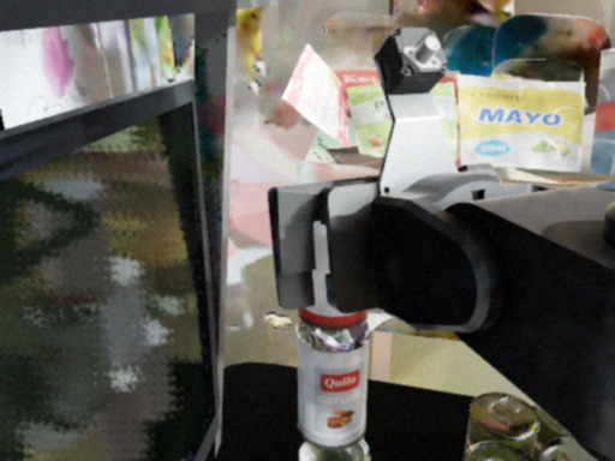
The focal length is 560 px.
* **the surface at <125, 171> distance from lens:** 29.7 centimetres
* **depth reading for the surface at <168, 223>:** 35.8 centimetres
* **the surface at <402, 166> observed depth:** 28.4 centimetres
* **distance the surface at <125, 171> to the surface at <16, 426>:** 13.4 centimetres
